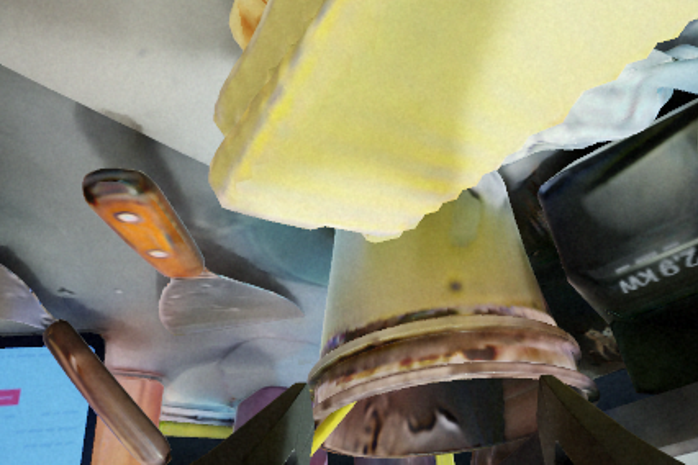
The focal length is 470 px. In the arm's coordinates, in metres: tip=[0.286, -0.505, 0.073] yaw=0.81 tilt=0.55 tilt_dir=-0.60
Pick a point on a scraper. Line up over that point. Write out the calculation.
Scraper: pixel (118, 203)
Going straight down, the gripper lands at: (399, 207)
Gap right in the image: about -0.107 m
Gap up in the image: about -0.024 m
Image right, in the arm's axes = (cos(yaw), sin(yaw)) = (cos(0.81), sin(0.81)) = (0.689, 0.724)
Image up, in the arm's axes = (-sin(yaw), cos(yaw)) = (-0.724, 0.689)
Move = gap right * image right + gap up * image up = -0.107 * (0.689, 0.724) + (-0.024) * (-0.724, 0.689) = (-0.056, -0.094) m
New position = tip + move = (0.286, -0.505) + (-0.056, -0.094) = (0.230, -0.599) m
Length of the move = sqrt((-0.056)^2 + (-0.094)^2) = 0.109 m
Lined up before the move (within 0.02 m)? 0.109 >= 0.02, so no
